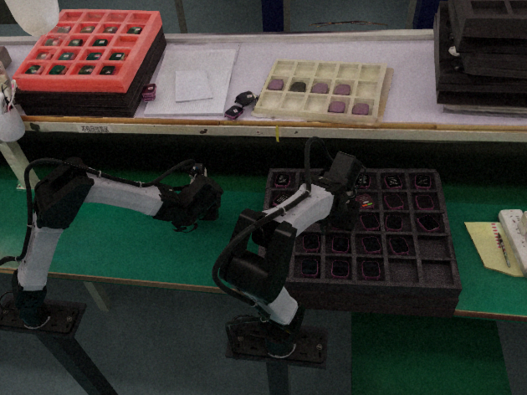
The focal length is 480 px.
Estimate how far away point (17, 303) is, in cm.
107.9
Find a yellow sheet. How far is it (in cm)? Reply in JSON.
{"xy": [483, 232], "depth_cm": 120.8}
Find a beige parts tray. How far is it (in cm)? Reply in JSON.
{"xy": [374, 75], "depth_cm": 126.0}
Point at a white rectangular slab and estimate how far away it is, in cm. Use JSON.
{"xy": [190, 79], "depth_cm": 132.9}
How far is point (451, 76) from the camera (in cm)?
104.6
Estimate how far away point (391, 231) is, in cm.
113.0
